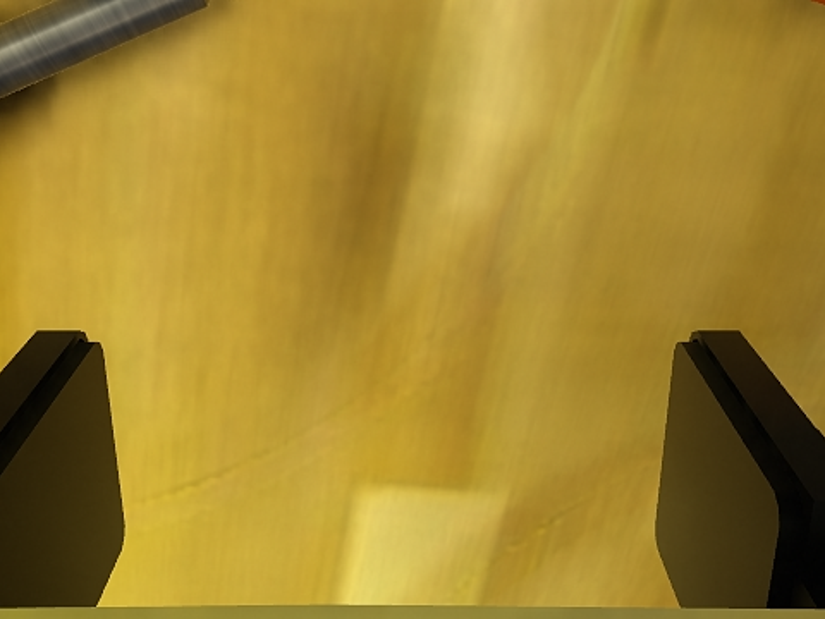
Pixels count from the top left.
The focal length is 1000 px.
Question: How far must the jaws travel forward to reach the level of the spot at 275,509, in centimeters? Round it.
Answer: 7 centimeters

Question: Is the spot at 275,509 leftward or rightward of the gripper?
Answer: left

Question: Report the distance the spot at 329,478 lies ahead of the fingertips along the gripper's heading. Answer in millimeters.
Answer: 73 millimeters

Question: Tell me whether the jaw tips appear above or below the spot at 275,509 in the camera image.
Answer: above

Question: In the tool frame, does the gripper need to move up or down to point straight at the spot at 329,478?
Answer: down

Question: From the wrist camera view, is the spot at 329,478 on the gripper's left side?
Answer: yes

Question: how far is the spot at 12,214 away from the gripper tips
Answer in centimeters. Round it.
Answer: 9 centimeters

